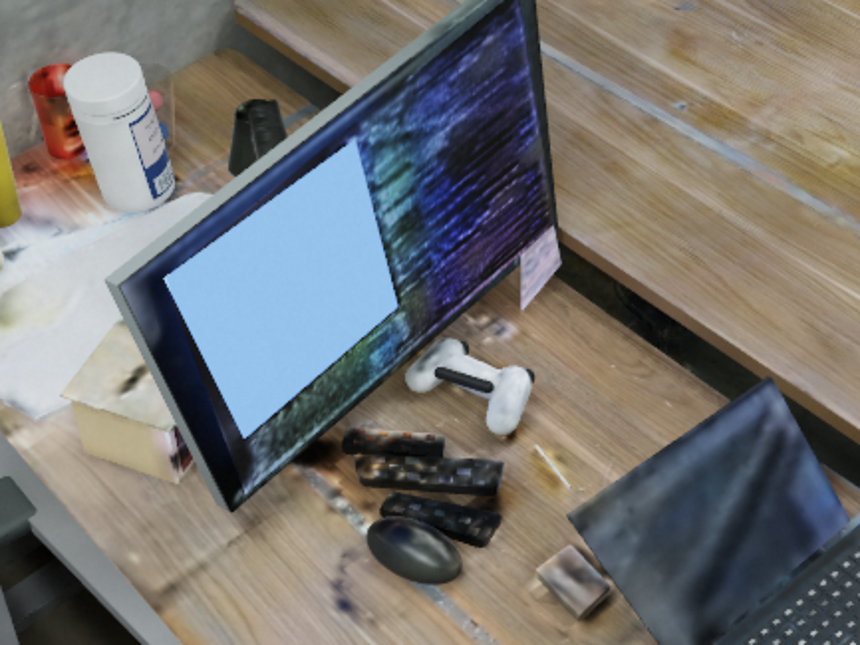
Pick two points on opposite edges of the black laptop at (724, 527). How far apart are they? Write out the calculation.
True size ≈ 19.8 cm
Edges: (667, 444), (768, 591)
Size in pixels = √((768 - 667)² + (591 - 444)²) = 178 px
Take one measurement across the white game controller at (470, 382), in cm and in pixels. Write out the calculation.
True size ≈ 14.6 cm
Edges: (417, 360), (524, 406)
Size in pixels = √((524 - 417)² + (406 - 360)²) = 116 px
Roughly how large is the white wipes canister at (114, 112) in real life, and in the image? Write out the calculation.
True size ≈ 22.5 cm
Edges: (94, 56), (148, 208)
Size in pixels = √((148 - 94)² + (208 - 56)²) = 161 px
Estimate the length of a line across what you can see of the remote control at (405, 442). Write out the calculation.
True size ≈ 12.2 cm
Edges: (343, 440), (444, 444)
Size in pixels = √((444 - 343)² + (444 - 440)²) = 101 px
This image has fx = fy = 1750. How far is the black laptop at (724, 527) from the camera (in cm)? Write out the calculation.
Depth = focal length · true size / size in pixels = 1750 · 19.8 / 178 = 194.7 cm
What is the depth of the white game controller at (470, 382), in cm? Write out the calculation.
Depth = focal length · true size / size in pixels = 1750 · 14.6 / 116 = 220.3 cm
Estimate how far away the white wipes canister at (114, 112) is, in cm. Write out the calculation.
Depth = focal length · true size / size in pixels = 1750 · 22.5 / 161 = 244.6 cm
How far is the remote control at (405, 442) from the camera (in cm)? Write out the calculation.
Depth = focal length · true size / size in pixels = 1750 · 12.2 / 101 = 211.4 cm
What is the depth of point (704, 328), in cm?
213.3
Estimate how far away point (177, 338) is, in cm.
178.5
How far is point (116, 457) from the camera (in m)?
2.13
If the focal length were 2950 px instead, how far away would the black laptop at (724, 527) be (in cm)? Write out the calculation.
Depth = focal length · true size / size in pixels = 2950 · 19.8 / 178 = 328.1 cm
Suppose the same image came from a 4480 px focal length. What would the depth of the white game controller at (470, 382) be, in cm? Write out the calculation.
Depth = focal length · true size / size in pixels = 4480 · 14.6 / 116 = 563.9 cm
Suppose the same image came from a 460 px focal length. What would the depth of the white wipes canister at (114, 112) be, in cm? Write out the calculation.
Depth = focal length · true size / size in pixels = 460 · 22.5 / 161 = 64.3 cm
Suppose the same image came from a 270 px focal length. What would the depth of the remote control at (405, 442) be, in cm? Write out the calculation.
Depth = focal length · true size / size in pixels = 270 · 12.2 / 101 = 32.6 cm
